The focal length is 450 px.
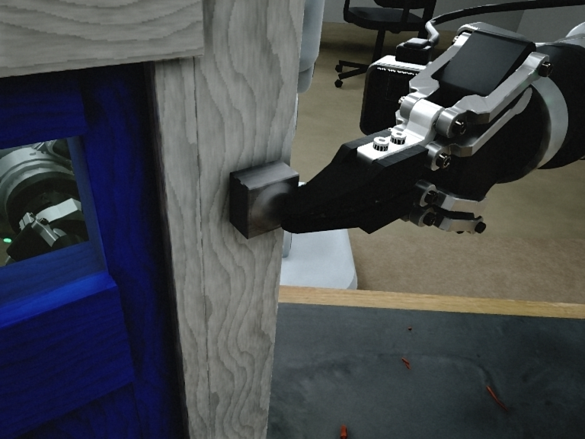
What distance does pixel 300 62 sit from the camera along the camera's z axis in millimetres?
769

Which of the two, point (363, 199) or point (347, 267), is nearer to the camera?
point (363, 199)

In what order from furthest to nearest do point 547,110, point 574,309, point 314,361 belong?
1. point 574,309
2. point 314,361
3. point 547,110

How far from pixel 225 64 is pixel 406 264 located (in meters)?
1.603

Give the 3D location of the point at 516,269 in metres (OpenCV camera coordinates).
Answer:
(0.839, 0.187, 1.684)

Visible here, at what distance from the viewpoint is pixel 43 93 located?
0.103 m

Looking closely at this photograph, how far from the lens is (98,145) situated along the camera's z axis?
12.4 cm

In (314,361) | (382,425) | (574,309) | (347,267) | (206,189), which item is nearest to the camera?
(206,189)

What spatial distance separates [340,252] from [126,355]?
1096mm

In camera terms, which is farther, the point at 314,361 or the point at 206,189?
the point at 314,361

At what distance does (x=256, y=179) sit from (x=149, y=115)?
0.037 m

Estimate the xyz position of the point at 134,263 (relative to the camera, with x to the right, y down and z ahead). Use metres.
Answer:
(-0.053, 0.015, 0.152)

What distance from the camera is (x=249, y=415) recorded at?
0.788ft

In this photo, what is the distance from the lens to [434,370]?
0.388 metres

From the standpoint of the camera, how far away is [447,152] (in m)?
0.173

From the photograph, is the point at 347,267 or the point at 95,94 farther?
the point at 347,267

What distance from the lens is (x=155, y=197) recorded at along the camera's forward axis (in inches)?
5.65

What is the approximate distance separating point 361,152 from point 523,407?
1.043ft

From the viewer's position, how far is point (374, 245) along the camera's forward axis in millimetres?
1730

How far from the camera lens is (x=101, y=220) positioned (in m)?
0.136

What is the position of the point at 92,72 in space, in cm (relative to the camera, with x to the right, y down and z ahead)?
(-5.0, -3.7, 11.3)

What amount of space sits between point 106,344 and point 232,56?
0.343 ft
